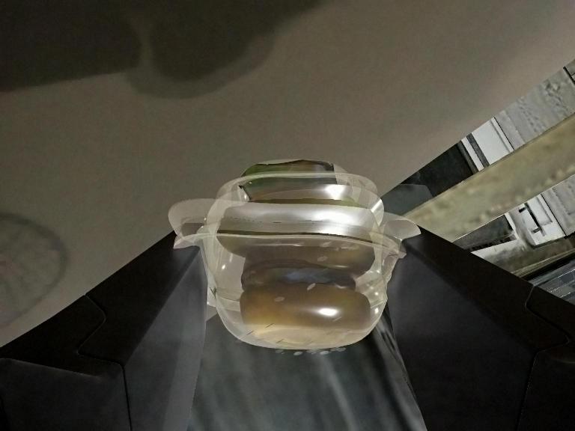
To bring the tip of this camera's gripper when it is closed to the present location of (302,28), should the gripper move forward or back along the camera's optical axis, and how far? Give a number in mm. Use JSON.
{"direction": "forward", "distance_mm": 55}

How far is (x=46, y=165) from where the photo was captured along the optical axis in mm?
177

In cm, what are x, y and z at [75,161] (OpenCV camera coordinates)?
(-6.3, -1.6, 18.2)

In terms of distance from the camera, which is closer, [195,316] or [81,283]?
[195,316]

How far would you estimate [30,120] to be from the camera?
0.154 meters

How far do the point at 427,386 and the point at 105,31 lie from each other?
0.331 feet

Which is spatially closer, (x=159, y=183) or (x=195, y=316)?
(x=195, y=316)

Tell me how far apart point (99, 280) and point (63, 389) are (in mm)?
256

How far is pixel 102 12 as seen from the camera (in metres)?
0.130

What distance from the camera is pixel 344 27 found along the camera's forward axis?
0.584 feet

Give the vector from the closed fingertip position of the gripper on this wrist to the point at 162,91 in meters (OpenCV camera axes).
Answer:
(-0.035, -0.040, 0.054)

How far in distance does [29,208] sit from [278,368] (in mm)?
641

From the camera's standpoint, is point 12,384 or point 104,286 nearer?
point 12,384

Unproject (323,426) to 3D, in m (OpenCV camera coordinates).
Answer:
(0.047, 0.276, 0.799)

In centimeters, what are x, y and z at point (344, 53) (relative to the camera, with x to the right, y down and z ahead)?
(1.8, -5.1, 19.3)

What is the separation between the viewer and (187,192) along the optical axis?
24.0cm

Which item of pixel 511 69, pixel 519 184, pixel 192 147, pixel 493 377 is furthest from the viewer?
pixel 519 184

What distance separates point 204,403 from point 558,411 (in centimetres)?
69.5

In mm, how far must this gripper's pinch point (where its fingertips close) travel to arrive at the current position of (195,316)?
26

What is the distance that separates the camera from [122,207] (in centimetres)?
22.7

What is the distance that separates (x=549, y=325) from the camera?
0.069 metres

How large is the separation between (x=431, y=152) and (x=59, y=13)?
0.809ft

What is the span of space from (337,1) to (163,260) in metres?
0.104

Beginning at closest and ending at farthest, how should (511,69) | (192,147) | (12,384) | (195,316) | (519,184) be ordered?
(12,384), (195,316), (192,147), (511,69), (519,184)

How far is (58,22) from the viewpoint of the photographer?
12.7cm

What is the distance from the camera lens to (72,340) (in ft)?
0.214

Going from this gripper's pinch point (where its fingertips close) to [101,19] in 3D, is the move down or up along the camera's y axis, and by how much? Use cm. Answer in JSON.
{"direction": "up", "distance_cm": 4.9}
